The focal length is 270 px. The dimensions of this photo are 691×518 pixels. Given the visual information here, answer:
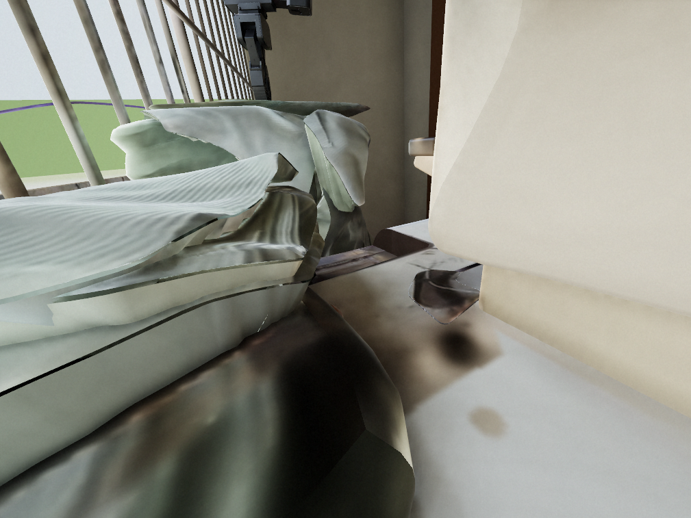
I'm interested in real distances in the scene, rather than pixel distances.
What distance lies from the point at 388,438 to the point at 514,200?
0.062 meters

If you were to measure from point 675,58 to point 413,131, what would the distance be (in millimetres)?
2363

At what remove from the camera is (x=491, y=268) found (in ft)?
0.374

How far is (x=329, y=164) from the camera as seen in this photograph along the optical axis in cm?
29.1

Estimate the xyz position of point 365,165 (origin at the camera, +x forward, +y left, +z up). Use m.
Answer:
(0.332, -0.025, 0.116)

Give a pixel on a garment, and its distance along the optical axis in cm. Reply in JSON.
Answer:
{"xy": [333, 153], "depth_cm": 29.6}

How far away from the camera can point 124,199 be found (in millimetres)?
104

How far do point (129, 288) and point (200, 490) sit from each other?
3.3 cm

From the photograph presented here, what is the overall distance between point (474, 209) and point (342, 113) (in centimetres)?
46.7

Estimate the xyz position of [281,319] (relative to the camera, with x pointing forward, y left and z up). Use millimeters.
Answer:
(73, 17, -16)

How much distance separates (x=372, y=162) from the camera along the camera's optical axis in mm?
2166

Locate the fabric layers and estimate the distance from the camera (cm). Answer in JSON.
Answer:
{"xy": [84, 385], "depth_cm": 4.0}

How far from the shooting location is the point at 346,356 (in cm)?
6.2

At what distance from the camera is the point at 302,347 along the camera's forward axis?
63 millimetres

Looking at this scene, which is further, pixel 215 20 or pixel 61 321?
pixel 215 20

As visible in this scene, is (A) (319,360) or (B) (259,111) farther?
(B) (259,111)

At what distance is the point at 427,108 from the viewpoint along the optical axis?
1949 mm

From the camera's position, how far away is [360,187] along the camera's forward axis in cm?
30.5

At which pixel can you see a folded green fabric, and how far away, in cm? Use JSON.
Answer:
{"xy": [85, 228], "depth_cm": 5.3}

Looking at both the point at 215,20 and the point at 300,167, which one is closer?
the point at 300,167
